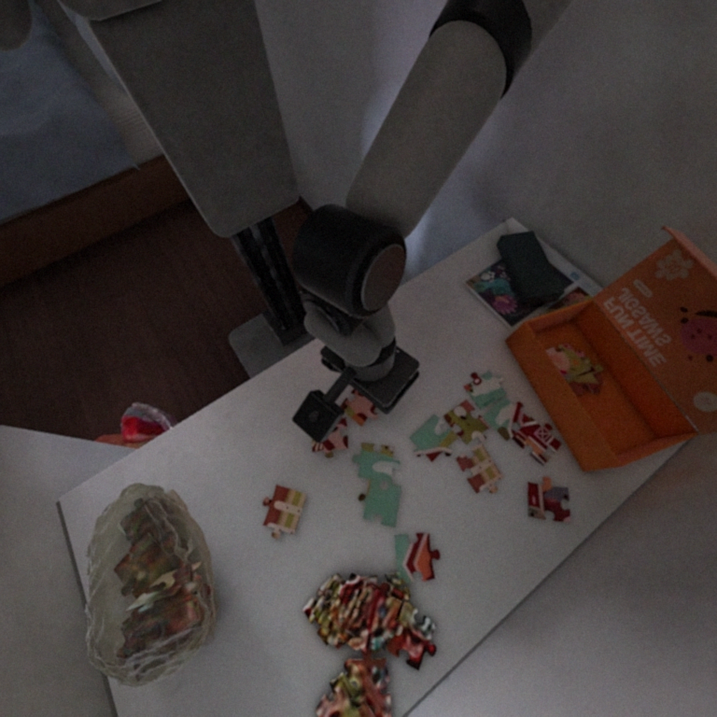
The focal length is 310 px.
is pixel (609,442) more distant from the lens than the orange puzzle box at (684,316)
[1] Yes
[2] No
[1]

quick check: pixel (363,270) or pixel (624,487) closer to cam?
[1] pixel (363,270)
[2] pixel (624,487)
[1]

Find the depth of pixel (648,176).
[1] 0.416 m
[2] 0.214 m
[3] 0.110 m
[1]

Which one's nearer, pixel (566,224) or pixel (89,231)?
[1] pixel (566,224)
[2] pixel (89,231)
[1]

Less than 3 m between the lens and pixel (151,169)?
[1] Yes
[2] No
[1]

